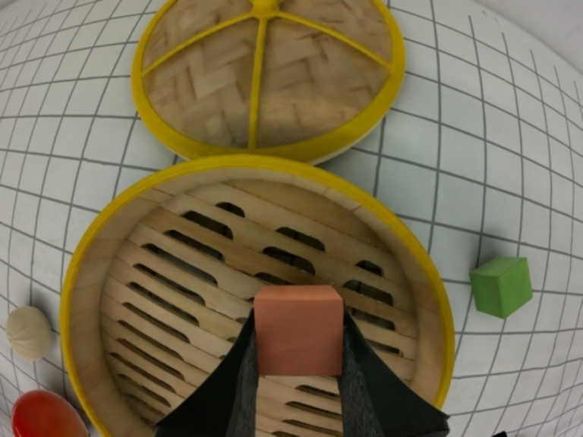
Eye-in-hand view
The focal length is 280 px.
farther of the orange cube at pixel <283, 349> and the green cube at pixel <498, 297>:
green cube
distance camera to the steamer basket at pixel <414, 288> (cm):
14.4
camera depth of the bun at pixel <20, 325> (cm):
14.2
